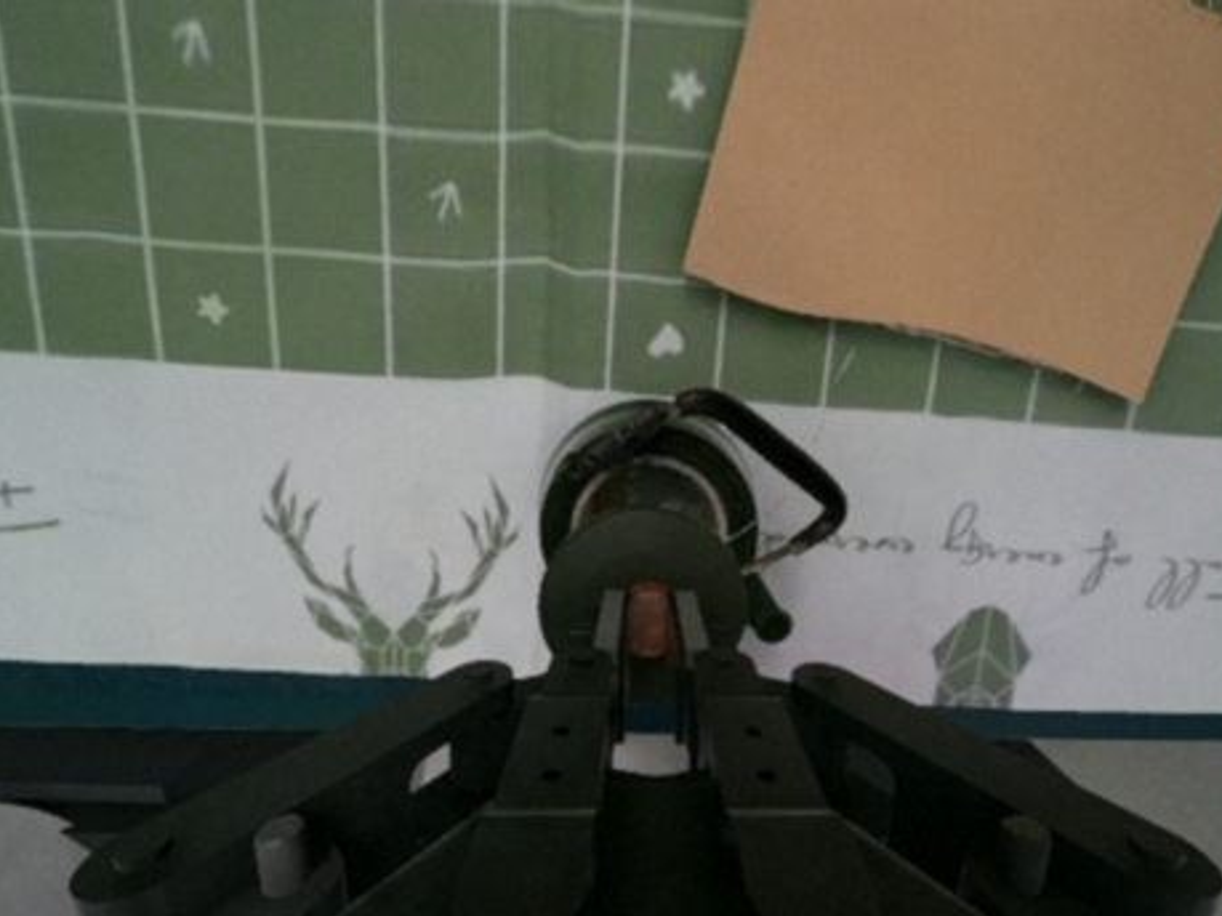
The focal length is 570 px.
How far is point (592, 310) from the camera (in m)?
0.246
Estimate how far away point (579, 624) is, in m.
0.138
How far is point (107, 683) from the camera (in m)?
0.280
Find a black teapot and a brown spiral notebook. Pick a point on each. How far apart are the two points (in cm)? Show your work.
Black teapot: pixel (584, 467), depth ≈ 18.8 cm
Brown spiral notebook: pixel (855, 206), depth ≈ 22.9 cm
Gap across the image ≈ 14.9 cm
Depth gap = 22.9 - 18.8 = 4.1 cm
Straight-line distance = √(gap across the image² + depth gap²) = √(14.9² + 4.1²) = 15.5 cm
